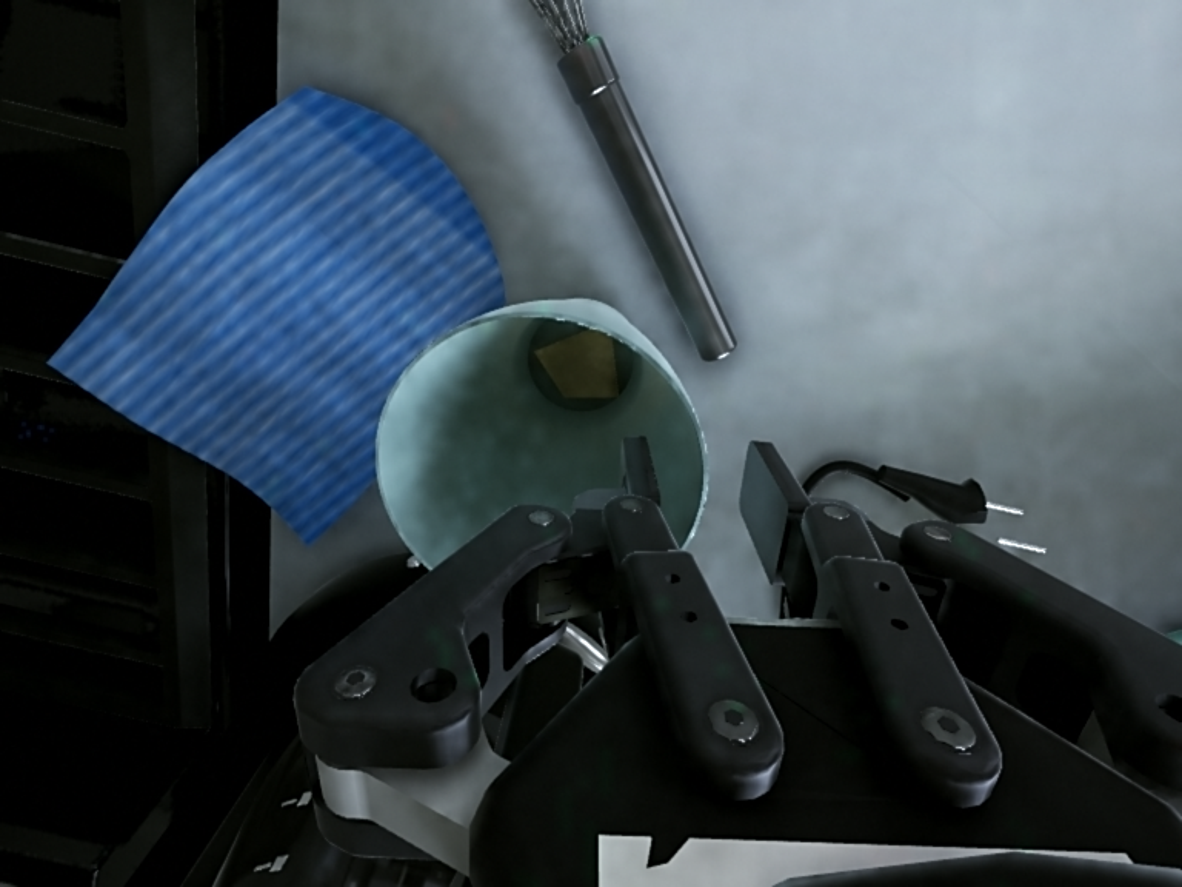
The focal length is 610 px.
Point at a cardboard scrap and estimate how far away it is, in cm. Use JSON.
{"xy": [593, 356], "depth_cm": 27.2}
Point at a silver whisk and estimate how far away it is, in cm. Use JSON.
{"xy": [608, 111], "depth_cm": 21.9}
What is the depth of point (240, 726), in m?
0.34
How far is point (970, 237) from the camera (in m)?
0.25
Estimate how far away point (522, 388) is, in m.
0.28
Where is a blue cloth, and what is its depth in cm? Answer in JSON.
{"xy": [242, 251], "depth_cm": 24.0}
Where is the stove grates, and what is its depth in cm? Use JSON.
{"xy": [182, 559], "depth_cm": 30.1}
